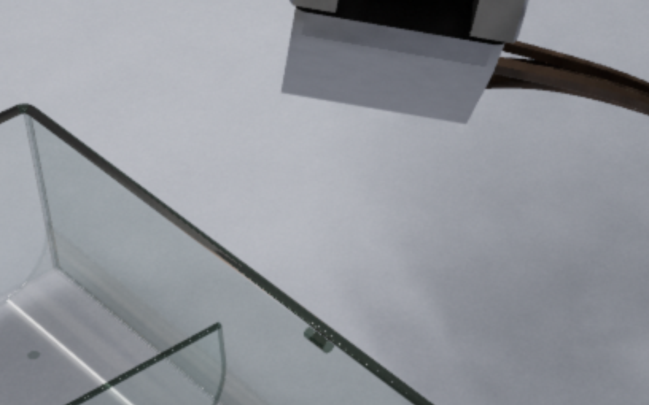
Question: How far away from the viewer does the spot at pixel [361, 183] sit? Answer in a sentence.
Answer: The spot at pixel [361, 183] sits 457 mm from the camera.

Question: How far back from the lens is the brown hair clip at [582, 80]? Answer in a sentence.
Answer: Seen from the camera, the brown hair clip at [582, 80] lies at a depth of 385 mm.

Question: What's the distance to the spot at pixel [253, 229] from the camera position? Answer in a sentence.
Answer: The z-distance from the camera to the spot at pixel [253, 229] is 445 mm.

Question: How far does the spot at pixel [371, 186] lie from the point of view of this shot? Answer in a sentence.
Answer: The distance between the camera and the spot at pixel [371, 186] comes out to 456 mm.

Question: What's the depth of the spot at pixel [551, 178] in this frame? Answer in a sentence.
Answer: The image puts the spot at pixel [551, 178] at a depth of 455 mm.

